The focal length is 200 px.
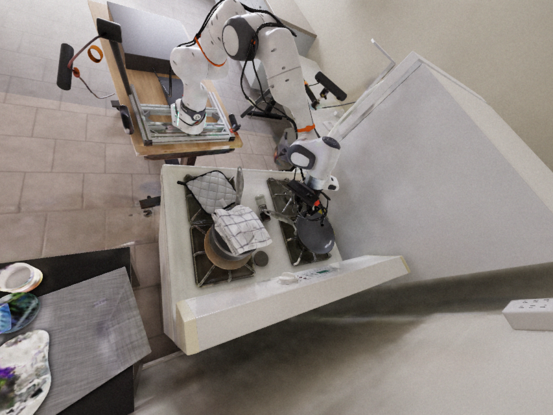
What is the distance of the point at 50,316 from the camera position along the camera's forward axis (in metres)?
0.54

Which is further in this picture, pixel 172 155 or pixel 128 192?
pixel 128 192

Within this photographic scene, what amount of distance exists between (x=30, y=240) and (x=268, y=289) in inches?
62.10

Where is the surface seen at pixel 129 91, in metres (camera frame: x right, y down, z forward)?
(-0.753, -0.589, 0.946)

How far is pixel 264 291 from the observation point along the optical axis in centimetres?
50.1

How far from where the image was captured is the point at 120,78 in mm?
1042

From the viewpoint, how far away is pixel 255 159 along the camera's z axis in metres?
2.32

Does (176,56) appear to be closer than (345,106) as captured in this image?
Yes

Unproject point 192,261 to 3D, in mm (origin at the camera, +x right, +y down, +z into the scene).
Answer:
(-297, 186, 665)

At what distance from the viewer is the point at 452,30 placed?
156.9cm

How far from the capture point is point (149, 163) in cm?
166.3

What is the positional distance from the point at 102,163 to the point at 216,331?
177.7 cm

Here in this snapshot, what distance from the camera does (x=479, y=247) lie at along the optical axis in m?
0.65

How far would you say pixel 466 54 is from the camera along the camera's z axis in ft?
5.00

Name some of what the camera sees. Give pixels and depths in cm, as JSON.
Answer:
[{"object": "frying pan", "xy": [319, 238], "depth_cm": 94.8}, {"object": "grey mat", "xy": [90, 326], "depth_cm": 57.3}]

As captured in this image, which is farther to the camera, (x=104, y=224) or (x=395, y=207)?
(x=104, y=224)

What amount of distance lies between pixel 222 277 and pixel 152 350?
37.83 inches

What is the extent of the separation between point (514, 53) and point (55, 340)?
8.498ft
